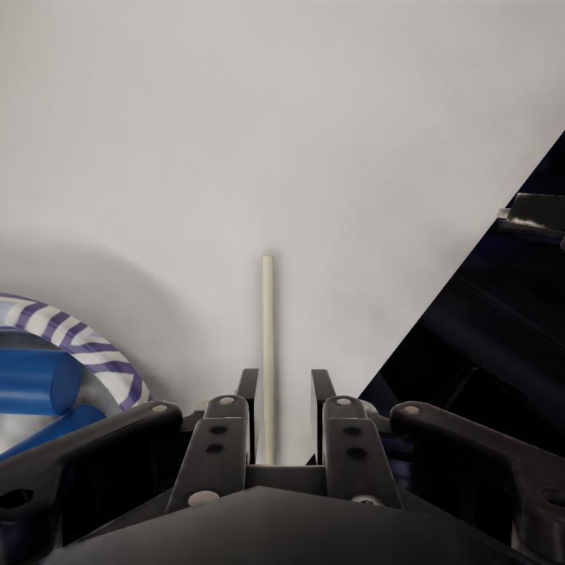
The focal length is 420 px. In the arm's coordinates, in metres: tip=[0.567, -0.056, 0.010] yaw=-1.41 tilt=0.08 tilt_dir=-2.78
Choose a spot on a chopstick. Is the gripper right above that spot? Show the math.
Chopstick: at (268, 397)
Spot straight below the gripper: (282, 351)
Offset right in the image ≈ -0.008 m
Offset up in the image ≈ -0.022 m
Image right, in the arm's axes = (cos(yaw), sin(yaw)) = (cos(-1.41), sin(-1.41)) = (0.160, -0.987)
Image up, in the arm's axes = (-sin(yaw), cos(yaw)) = (0.987, 0.160)
Move = offset right × image right + offset up × image up = -0.008 × (0.160, -0.987) + (-0.022) × (0.987, 0.160) = (-0.023, 0.004) m
Target = tip + move = (0.567, -0.056) + (-0.023, 0.004) = (0.544, -0.052) m
Distance to move = √((-0.023)² + 0.004²) = 0.023 m
Lined up (within 0.02 m)? 0.023 ≥ 0.02, so no
